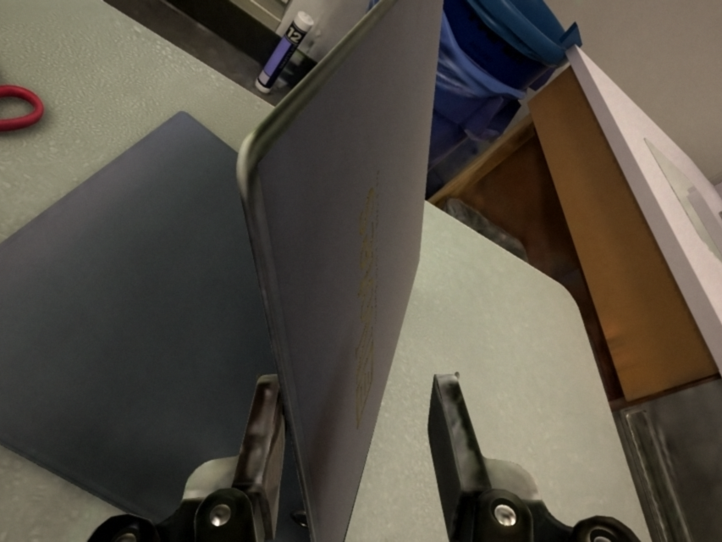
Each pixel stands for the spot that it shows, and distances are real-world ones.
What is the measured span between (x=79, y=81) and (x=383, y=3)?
1.033 feet

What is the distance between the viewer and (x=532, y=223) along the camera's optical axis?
1.578 metres

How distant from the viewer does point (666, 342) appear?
0.746m

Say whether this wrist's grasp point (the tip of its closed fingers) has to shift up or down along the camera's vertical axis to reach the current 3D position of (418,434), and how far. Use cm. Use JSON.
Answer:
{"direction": "down", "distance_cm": 9.9}

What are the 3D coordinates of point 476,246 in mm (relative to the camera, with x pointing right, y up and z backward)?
(153, 32, -628)

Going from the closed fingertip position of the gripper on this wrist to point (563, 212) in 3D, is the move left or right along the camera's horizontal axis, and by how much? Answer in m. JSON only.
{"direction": "right", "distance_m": 0.451}

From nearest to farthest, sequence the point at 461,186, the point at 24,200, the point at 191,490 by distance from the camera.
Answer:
the point at 191,490
the point at 24,200
the point at 461,186

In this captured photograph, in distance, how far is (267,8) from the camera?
1.742 meters

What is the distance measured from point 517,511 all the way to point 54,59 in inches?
17.09

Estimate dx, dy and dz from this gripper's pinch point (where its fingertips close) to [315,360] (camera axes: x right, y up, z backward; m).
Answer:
(-0.013, 0.012, 0.004)

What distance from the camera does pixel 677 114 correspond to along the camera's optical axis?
58.14 inches

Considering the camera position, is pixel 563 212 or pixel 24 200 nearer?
pixel 24 200

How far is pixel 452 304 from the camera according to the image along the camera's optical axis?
525 mm

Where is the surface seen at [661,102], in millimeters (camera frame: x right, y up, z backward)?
(936, 524, -1495)

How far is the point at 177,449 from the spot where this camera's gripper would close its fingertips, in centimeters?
17.6

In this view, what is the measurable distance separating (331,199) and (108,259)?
233 mm

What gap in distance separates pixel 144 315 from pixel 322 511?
178mm

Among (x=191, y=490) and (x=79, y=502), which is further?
(x=79, y=502)

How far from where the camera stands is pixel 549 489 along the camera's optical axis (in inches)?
18.40

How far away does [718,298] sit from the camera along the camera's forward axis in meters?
0.742

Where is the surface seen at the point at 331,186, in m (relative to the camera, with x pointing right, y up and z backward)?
(-0.008, 0.023, -0.129)

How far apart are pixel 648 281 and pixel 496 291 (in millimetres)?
381

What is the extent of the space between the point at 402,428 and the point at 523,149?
115.9cm

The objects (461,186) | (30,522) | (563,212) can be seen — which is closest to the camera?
(30,522)

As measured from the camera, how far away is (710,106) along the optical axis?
1424mm

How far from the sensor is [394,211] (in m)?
0.248

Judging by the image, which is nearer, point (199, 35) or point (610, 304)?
point (610, 304)
